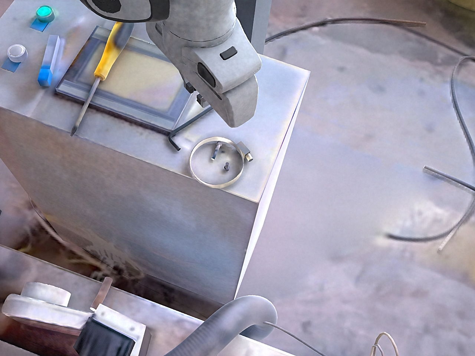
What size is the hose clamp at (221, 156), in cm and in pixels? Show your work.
Actual size ≈ 8.3 cm
Edge pixels: (197, 181), (235, 143)
Apparent size = √((235 - 197)² + (181 - 143)²) = 54 px
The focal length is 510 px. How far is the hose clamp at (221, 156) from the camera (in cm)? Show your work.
Distance = focal length · actual size / apparent size = 510 · 8.3 / 54 = 78.4 cm
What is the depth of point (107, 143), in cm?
76.1
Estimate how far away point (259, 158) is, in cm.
76.7
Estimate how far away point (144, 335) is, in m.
0.749
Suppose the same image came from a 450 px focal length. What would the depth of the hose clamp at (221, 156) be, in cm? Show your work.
Distance = focal length · actual size / apparent size = 450 · 8.3 / 54 = 69.2 cm
